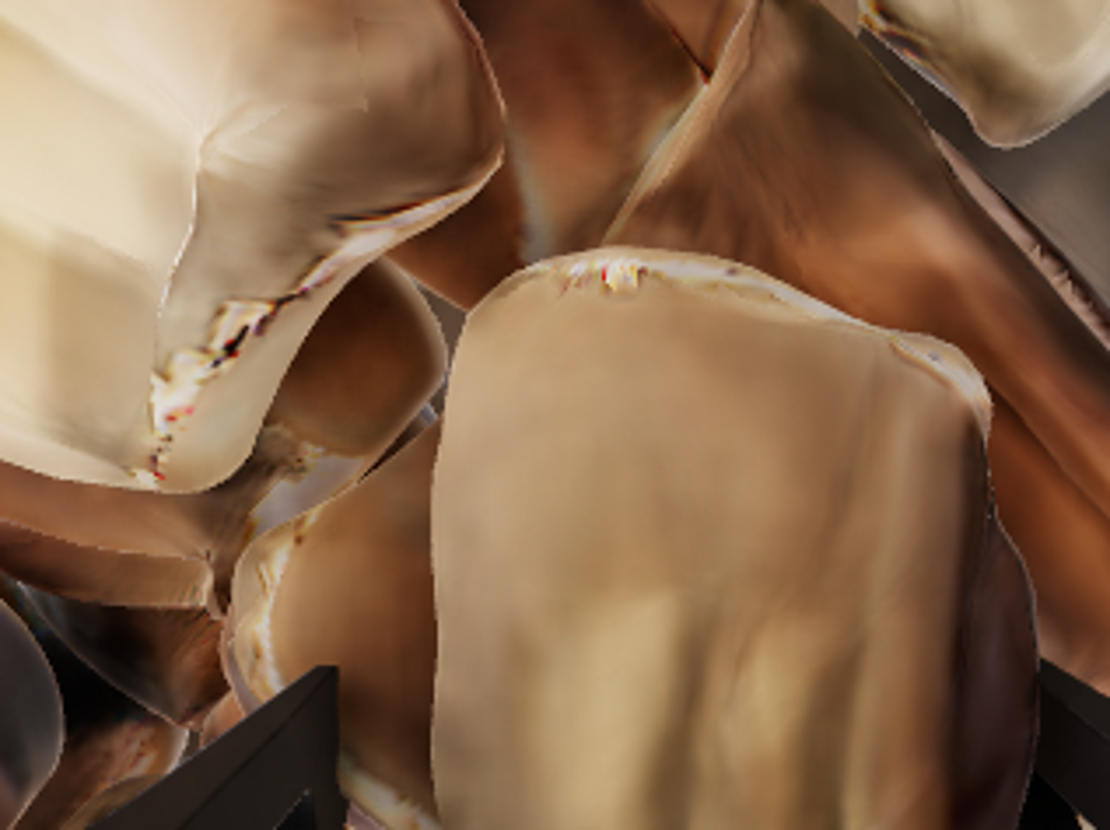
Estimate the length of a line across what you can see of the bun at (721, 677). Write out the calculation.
True span ≈ 6.0 cm
Edge pixels: (434, 677), (1035, 677)
Span in the image = 1035 - 434 = 601 px
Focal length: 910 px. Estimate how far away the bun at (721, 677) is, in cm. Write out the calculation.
Distance from the camera = focal length * true span / span in the image = 910 * 6.0 / 601 = 9.1 cm
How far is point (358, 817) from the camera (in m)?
0.116
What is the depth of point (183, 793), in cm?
7.9
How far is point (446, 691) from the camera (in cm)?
9.8
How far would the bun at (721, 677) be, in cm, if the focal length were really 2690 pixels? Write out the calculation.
Distance from the camera = focal length * true span / span in the image = 2690 * 6.0 / 601 = 26.9 cm
